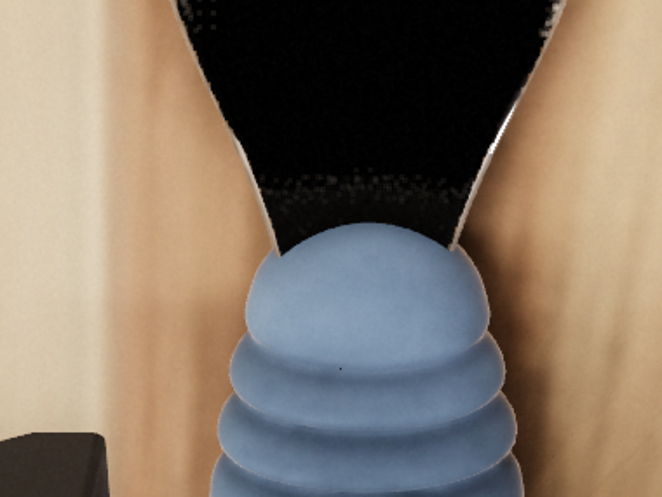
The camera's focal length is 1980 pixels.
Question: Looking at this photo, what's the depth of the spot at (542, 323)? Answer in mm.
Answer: The depth is 129 millimeters.

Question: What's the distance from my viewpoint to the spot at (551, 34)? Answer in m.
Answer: The camera is 0.113 meters from the spot at (551, 34).

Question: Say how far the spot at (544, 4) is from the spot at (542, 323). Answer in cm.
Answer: roughly 2.5 centimeters

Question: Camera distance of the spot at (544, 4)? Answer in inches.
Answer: The spot at (544, 4) sits about 4.4 inches away.

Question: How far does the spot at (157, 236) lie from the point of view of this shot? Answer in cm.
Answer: 12.4 centimeters from the camera.

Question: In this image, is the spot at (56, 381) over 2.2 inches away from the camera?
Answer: Yes

